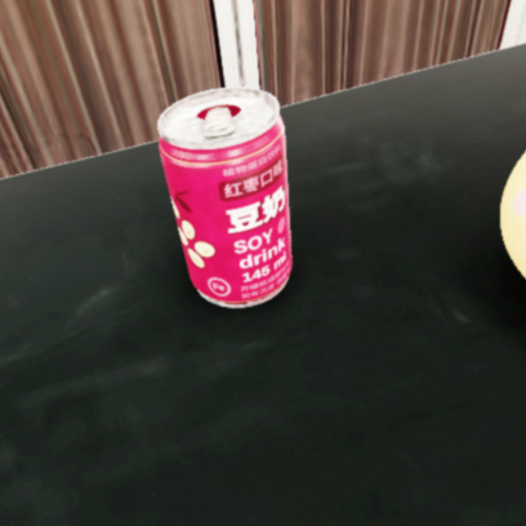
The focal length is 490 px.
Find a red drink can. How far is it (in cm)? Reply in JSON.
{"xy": [227, 219], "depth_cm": 20.1}
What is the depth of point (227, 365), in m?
0.21
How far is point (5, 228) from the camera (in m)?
0.33
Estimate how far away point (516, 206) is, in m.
0.19
